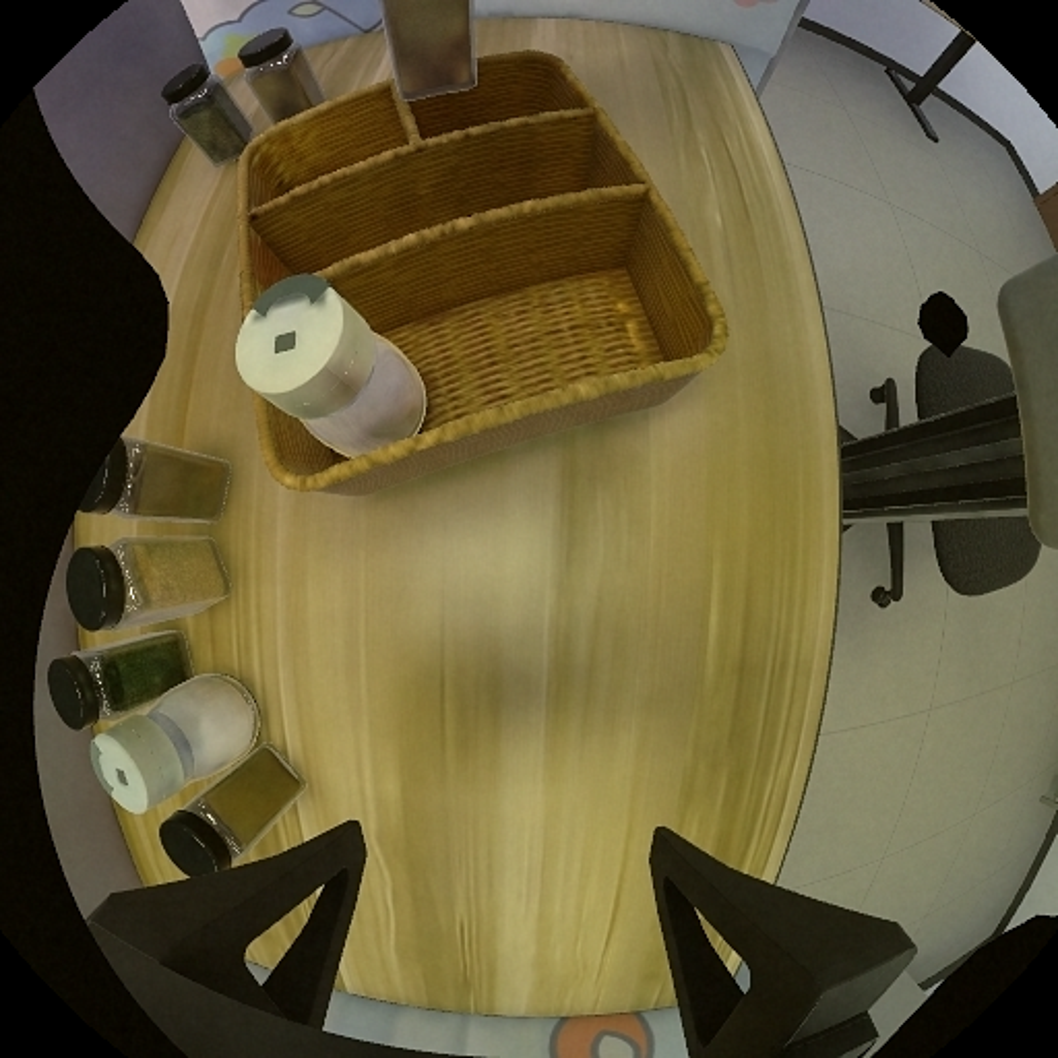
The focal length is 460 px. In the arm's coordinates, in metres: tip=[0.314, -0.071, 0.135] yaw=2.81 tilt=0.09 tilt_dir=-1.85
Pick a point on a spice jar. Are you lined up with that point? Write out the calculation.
Spice jar: pixel (153, 577)
Going straight down, the gripper lands at: (519, 683)
Offset right in the picture ≈ -0.192 m
Offset up in the picture ≈ 0.062 m
Picture right, in the arm's axes = (cos(yaw), sin(yaw)) = (cos(2.81), sin(2.81)) = (-0.946, 0.326)
Picture up, in the arm's axes = (-sin(yaw), cos(yaw)) = (-0.326, -0.946)
Move = offset right * picture right + offset up * picture up = -0.192 * (-0.946, 0.326) + 0.062 * (-0.326, -0.946) = (0.161, -0.121) m
Goal = tip + move = (0.314, -0.071) + (0.161, -0.121) = (0.475, -0.192) m
Distance to move = sqrt(0.161^2 + (-0.121)^2) = 0.201 m
Lined up (within 0.02 m)? 0.201 >= 0.02, so no
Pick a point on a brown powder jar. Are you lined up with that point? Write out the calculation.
Brown powder jar: pixel (180, 486)
Going straight down, the gripper lands at: (519, 683)
Offset right in the picture ≈ -0.191 m
Offset up in the picture ≈ 0.112 m
Picture right, in the arm's axes = (cos(yaw), sin(yaw)) = (cos(2.81), sin(2.81)) = (-0.946, 0.326)
Picture up, in the arm's axes = (-sin(yaw), cos(yaw)) = (-0.326, -0.946)
Move = offset right * picture right + offset up * picture up = -0.191 * (-0.946, 0.326) + 0.112 * (-0.326, -0.946) = (0.144, -0.168) m
Goal = tip + move = (0.314, -0.071) + (0.144, -0.168) = (0.458, -0.239) m
Distance to move = sqrt(0.144^2 + (-0.168)^2) = 0.221 m
Lined up (within 0.02 m)? 0.221 >= 0.02, so no
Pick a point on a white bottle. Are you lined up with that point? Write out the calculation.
White bottle: pixel (207, 713)
Going straight down, the gripper lands at: (519, 683)
Offset right in the picture ≈ -0.176 m
Offset up in the picture ≈ -0.017 m
Picture right, in the arm's axes = (cos(yaw), sin(yaw)) = (cos(2.81), sin(2.81)) = (-0.946, 0.326)
Picture up, in the arm's axes = (-sin(yaw), cos(yaw)) = (-0.326, -0.946)
Move = offset right * picture right + offset up * picture up = -0.176 * (-0.946, 0.326) + (-0.017) * (-0.326, -0.946) = (0.172, -0.041) m
Goal = tip + move = (0.314, -0.071) + (0.172, -0.041) = (0.486, -0.112) m
Distance to move = sqrt(0.172^2 + (-0.041)^2) = 0.177 m
Lined up (within 0.02 m)? 0.177 >= 0.02, so no
